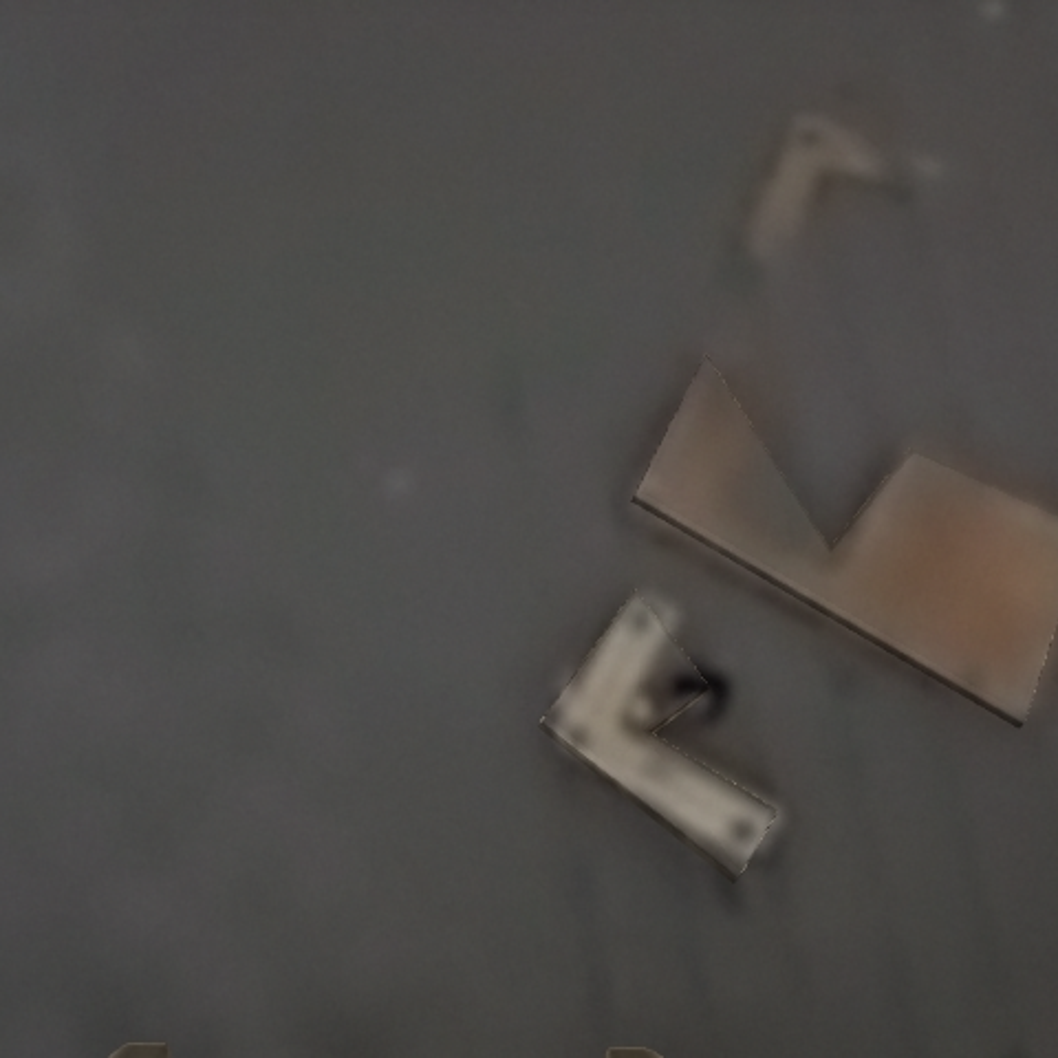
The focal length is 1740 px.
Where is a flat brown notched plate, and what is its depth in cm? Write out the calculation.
Location: (968, 571)
Edges: (666, 431), (1055, 629)
Span in pixels = sqrt((1055 - 666)**2 + (629 - 431)**2) = 436 px
True span ~ 3.8 cm
Distance from the camera = focal length * true span / span in pixels = 1740 * 3.8 / 436 = 15.2 cm
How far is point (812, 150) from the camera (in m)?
0.170
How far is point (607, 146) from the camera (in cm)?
17.0
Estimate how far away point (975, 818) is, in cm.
14.7
